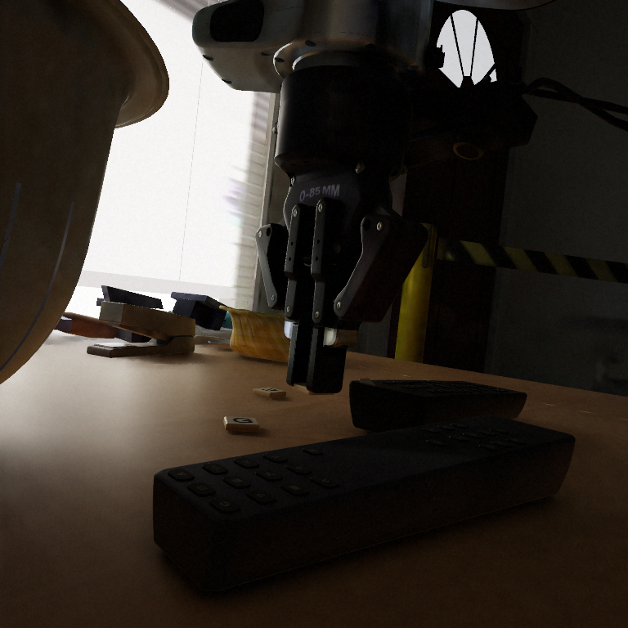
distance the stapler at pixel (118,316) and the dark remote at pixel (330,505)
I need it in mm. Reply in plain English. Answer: Measured point to point, the stapler at pixel (118,316) and the dark remote at pixel (330,505) are 452 mm apart.
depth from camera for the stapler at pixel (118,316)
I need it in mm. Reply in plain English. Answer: Measured from the camera, the stapler at pixel (118,316) is 548 mm away.
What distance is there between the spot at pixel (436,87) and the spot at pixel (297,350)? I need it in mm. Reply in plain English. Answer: The vector from the spot at pixel (436,87) to the spot at pixel (297,350) has a length of 1647 mm.
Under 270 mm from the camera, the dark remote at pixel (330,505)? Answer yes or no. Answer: Yes
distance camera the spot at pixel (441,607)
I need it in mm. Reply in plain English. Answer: The estimated depth of the spot at pixel (441,607) from the camera is 139 mm.
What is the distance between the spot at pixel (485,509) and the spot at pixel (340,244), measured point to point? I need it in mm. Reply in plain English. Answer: Going straight from the spot at pixel (485,509) to the spot at pixel (340,244) covers 152 mm.
